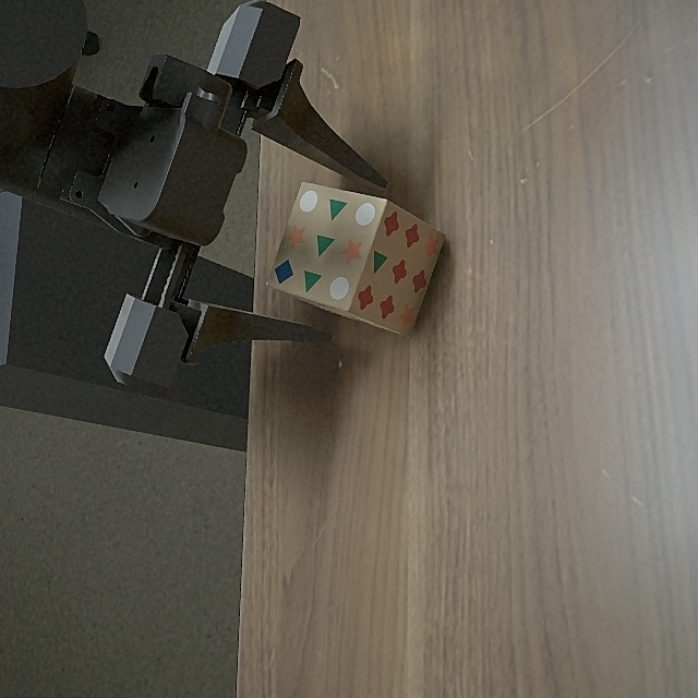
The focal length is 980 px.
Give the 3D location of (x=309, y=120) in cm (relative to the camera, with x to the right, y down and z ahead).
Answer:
(-1.9, -10.9, 47.1)

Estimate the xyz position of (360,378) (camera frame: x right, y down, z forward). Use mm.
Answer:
(6, 16, 524)

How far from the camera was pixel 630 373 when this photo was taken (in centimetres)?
43.8

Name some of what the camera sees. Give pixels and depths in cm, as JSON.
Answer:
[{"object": "cube", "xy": [399, 252], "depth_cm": 48.4}]

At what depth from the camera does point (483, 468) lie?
47.0 centimetres

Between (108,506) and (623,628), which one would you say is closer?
(623,628)

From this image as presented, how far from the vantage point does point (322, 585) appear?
1.674 ft

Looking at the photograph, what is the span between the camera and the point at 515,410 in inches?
18.39

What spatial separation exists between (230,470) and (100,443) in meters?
0.35

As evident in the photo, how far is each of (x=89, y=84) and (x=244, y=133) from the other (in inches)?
21.10

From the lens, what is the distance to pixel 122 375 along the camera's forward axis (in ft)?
1.47

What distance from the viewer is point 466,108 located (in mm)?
521

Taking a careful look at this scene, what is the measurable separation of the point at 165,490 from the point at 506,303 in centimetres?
142.0

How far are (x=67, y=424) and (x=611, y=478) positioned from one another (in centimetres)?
172.6

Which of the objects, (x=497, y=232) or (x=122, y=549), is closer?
(x=497, y=232)

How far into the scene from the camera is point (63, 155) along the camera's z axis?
42.7 cm

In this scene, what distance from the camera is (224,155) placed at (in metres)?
0.40

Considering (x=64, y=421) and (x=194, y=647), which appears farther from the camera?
(x=64, y=421)
